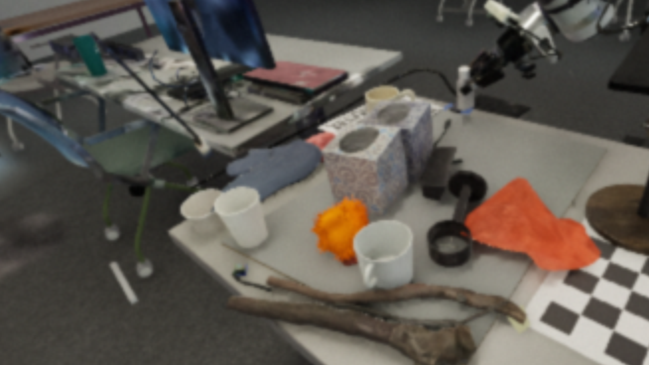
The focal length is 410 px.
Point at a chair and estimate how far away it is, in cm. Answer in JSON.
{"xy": [122, 149], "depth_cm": 171.9}
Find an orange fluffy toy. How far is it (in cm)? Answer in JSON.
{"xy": [330, 233], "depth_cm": 66.9}
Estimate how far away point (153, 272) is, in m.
1.832
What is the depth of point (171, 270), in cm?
182.7
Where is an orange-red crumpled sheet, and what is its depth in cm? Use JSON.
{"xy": [522, 209], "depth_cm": 71.2}
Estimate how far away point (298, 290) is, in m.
0.648
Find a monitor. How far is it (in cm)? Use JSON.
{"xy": [189, 12], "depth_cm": 104.3}
